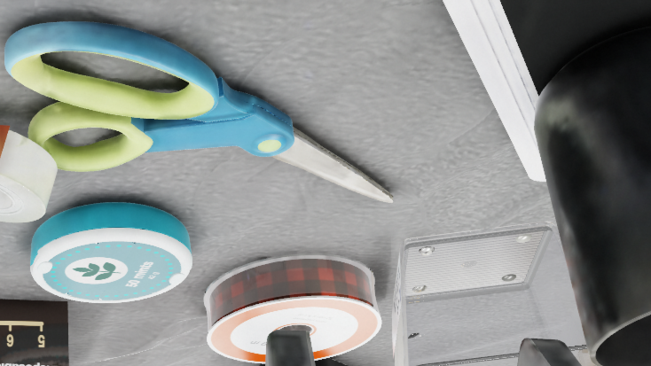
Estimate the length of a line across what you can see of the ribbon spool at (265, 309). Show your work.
Physical size ≈ 9.3 cm
Edge pixels: (206, 314), (375, 302)
Size in pixels = √((375 − 206)² + (314 − 302)²) = 169 px
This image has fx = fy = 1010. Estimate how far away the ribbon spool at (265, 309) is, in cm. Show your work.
Depth = focal length × physical size ÷ size in pixels = 1010 × 9.3 ÷ 169 = 55.6 cm
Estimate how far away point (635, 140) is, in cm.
33.4
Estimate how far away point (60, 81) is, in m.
0.366
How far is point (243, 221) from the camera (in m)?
0.498
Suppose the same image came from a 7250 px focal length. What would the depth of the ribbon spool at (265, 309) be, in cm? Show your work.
Depth = focal length × physical size ÷ size in pixels = 7250 × 9.3 ÷ 169 = 399.0 cm
